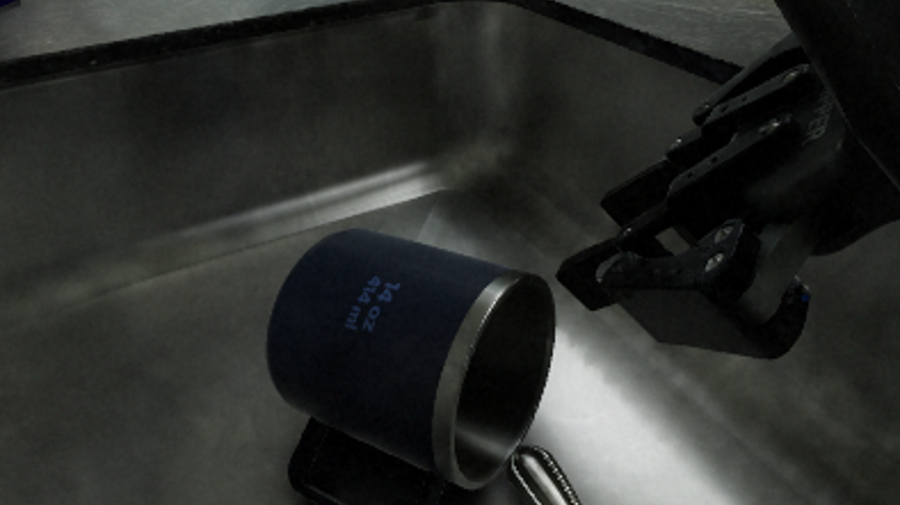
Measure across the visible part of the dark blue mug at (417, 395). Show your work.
True span ≈ 12.2 cm
Edge pixels: (264, 354), (529, 426)
Span in pixels = √((529 - 264)² + (426 - 354)²) = 275 px
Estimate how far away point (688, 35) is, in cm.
35.1
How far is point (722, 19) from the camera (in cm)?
37.2
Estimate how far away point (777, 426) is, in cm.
31.0
